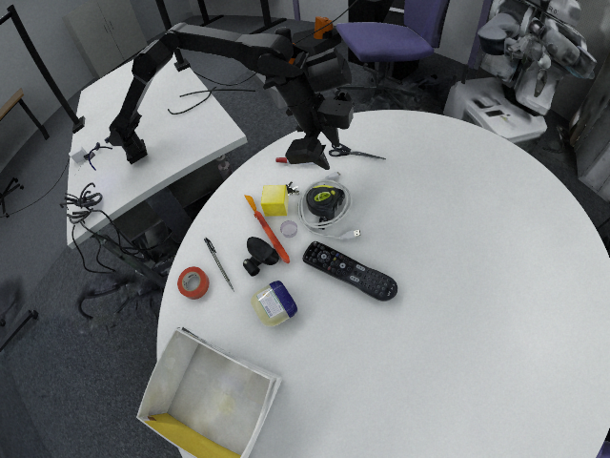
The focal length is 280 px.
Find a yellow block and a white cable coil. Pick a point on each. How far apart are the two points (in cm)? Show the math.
Yellow block: pixel (275, 199), depth: about 57.1 cm
White cable coil: pixel (354, 234), depth: about 54.8 cm
Difference in the image plane: about 17.2 cm
Depth difference = 57.1 - 54.8 = 2.3 cm
Straight-line distance = sqrt(difference in the image plane^2 + depth difference^2) = sqrt(17.2^2 + 2.3^2) = 17.4 cm
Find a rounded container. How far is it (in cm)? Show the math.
Position in the image: (269, 299)
Opposite edges: (263, 287), (283, 321)
Apparent span = sqrt((283 - 263)^2 + (321 - 287)^2) = 39 px
True span: about 7.1 cm
Distance from the camera = focal length * true span / apparent span = 280 * 7.1 / 39 = 51.0 cm
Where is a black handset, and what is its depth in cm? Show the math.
Position in the image: (325, 258)
Opposite edges: (306, 249), (396, 294)
Apparent span = sqrt((396 - 306)^2 + (294 - 249)^2) = 101 px
True span: about 19.2 cm
Distance from the camera = focal length * true span / apparent span = 280 * 19.2 / 101 = 53.2 cm
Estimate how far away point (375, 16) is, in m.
1.71
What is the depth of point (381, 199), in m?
0.61
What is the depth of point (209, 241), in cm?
59.1
